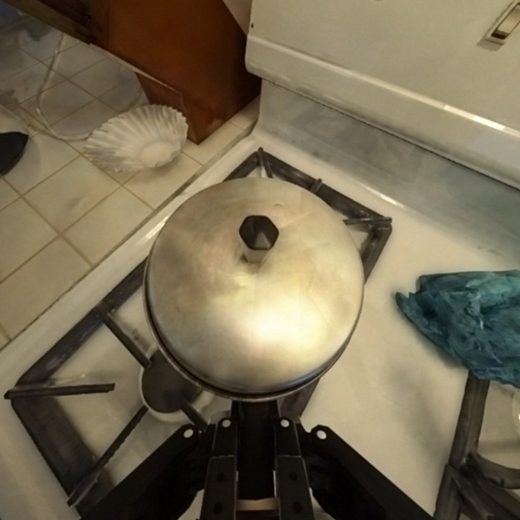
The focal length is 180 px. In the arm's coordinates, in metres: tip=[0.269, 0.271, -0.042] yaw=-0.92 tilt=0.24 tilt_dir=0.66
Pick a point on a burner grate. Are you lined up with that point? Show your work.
Burner grate: at (74, 476)
Going straight down, the gripper lands at: (254, 375)
Gap right in the image ≈ -0.169 m
Gap up in the image ≈ -0.083 m
Image right, in the arm's axes = (cos(yaw), sin(yaw)) = (cos(-0.92), sin(-0.92)) = (0.606, -0.796)
Image up, in the arm's axes = (-sin(yaw), cos(yaw)) = (0.796, 0.606)
Move = gap right × image right + gap up × image up = -0.169 × (0.606, -0.796) + (-0.083) × (0.796, 0.606) = (-0.168, 0.084) m
New position = tip + move = (0.269, 0.271) + (-0.168, 0.084) = (0.101, 0.355) m
Distance to move = √((-0.168)² + 0.084²) = 0.188 m
Lined up (within 0.02 m)? 0.188 ≥ 0.02, so no
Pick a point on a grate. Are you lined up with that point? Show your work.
Grate: at (383, 234)
Going straight down, the gripper lands at: (254, 375)
Gap right in the image ≈ 0.191 m
Gap up in the image ≈ 0.167 m
Image right, in the arm's axes = (cos(yaw), sin(yaw)) = (cos(-0.92), sin(-0.92)) = (0.606, -0.796)
Image up, in the arm's axes = (-sin(yaw), cos(yaw)) = (0.796, 0.606)
Move = gap right × image right + gap up × image up = 0.191 × (0.606, -0.796) + 0.167 × (0.796, 0.606) = (0.249, -0.051) m
New position = tip + move = (0.269, 0.271) + (0.249, -0.051) = (0.518, 0.220) m
Distance to move = √(0.249² + (-0.051)²) = 0.254 m
Lined up (within 0.02 m)? 0.254 ≥ 0.02, so no
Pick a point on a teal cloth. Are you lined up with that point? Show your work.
Teal cloth: at (496, 330)
Going straight down, the gripper lands at: (254, 375)
Gap right in the image ≈ 0.225 m
Gap up in the image ≈ 0.044 m
Image right, in the arm's axes = (cos(yaw), sin(yaw)) = (cos(-0.92), sin(-0.92)) = (0.606, -0.796)
Image up, in the arm's axes = (-sin(yaw), cos(yaw)) = (0.796, 0.606)
Move = gap right × image right + gap up × image up = 0.225 × (0.606, -0.796) + 0.044 × (0.796, 0.606) = (0.171, -0.152) m
New position = tip + move = (0.269, 0.271) + (0.171, -0.152) = (0.440, 0.119) m
Distance to move = √(0.171² + (-0.152)²) = 0.229 m
Lined up (within 0.02 m)? 0.229 ≥ 0.02, so no
